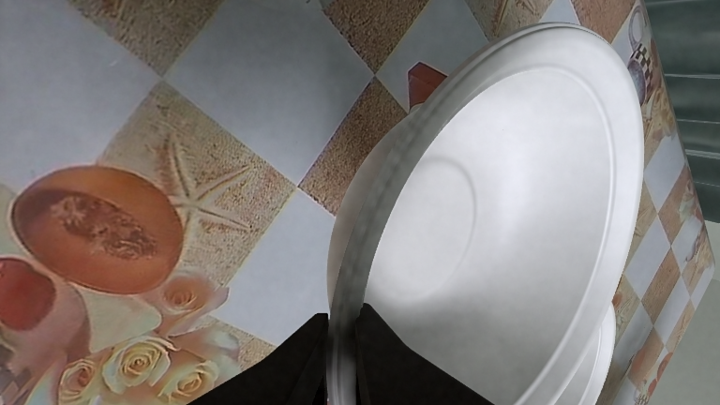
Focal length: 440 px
How much distance lies between pixel x=88, y=251 and pixel x=532, y=43, point to point? (in inches) Number only.
Answer: 6.0
How far back from the lens is pixel x=437, y=210? (in inches) Number only.
Answer: 6.2
Along the viewing direction, how far away is pixel x=88, y=251? (in inches) Number only.
Answer: 6.0
How much is the distance from pixel x=437, y=210 to pixel x=462, y=25? (in inches) Number only.
Answer: 4.7
Please report the distance between the lens and pixel x=462, y=25. (in inches) Number only.
Answer: 8.9
